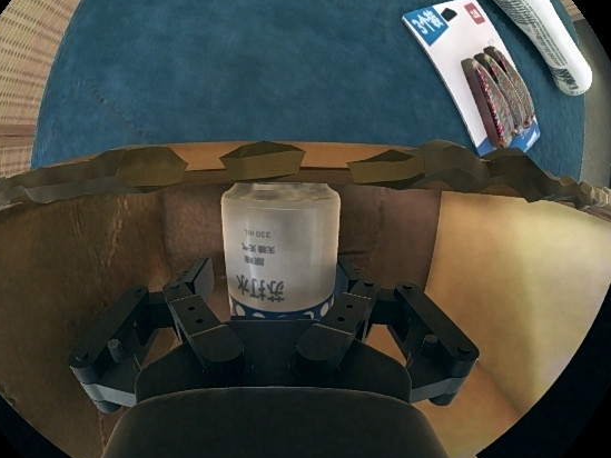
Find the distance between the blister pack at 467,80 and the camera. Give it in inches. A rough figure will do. 6 in, roughly.
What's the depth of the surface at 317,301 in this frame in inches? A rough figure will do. That's 5 in.
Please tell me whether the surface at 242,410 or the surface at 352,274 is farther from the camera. The surface at 352,274 is the more distant one.
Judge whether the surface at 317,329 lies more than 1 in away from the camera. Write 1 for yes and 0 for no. 1
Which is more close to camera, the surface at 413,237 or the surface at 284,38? Closer: the surface at 284,38
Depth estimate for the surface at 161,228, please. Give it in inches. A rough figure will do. It's 6 in away.
